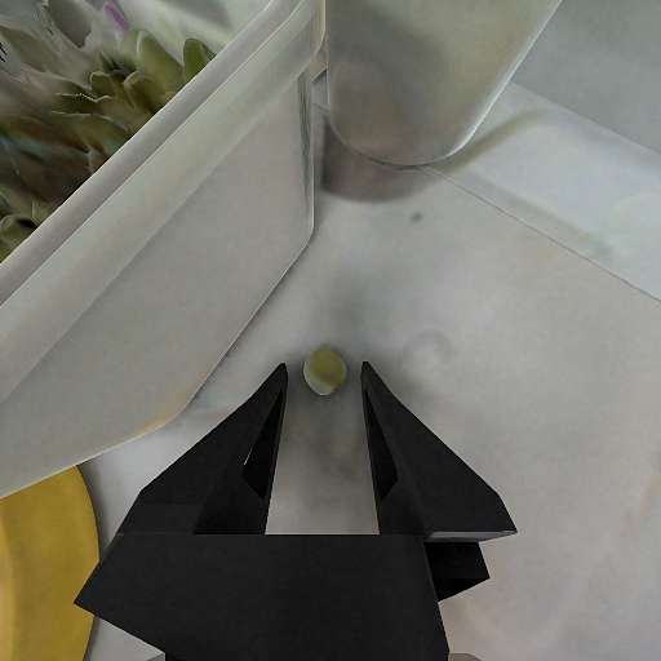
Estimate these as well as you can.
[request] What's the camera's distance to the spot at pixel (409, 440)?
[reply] About 62 mm
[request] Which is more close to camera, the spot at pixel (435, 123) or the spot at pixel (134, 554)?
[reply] The spot at pixel (134, 554)
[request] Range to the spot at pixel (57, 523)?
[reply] About 104 mm
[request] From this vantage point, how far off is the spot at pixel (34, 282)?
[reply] About 38 mm
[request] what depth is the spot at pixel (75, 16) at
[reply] About 94 mm
